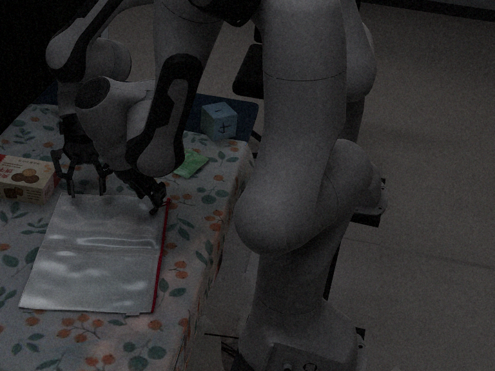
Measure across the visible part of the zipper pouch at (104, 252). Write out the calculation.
True size ≈ 24.2 cm
Edges: (39, 248), (162, 257)
Apparent size = √((162 - 39)² + (257 - 248)²) = 123 px
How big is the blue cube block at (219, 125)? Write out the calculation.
True size ≈ 9.6 cm
Edges: (215, 103), (222, 139)
Apparent size = √((222 - 215)² + (139 - 103)²) = 37 px
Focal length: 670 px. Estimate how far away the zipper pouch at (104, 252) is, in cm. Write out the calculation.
Depth = focal length · true size / apparent size = 670 · 24.2 / 123 = 131.8 cm
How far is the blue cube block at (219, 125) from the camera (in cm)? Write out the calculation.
Depth = focal length · true size / apparent size = 670 · 9.6 / 37 = 173.8 cm
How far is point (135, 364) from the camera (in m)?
1.128
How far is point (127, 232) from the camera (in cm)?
138.9
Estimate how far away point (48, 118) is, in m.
1.725
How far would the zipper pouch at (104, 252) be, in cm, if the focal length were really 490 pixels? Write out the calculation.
Depth = focal length · true size / apparent size = 490 · 24.2 / 123 = 96.4 cm
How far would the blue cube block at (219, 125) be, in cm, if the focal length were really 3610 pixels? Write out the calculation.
Depth = focal length · true size / apparent size = 3610 · 9.6 / 37 = 936.6 cm
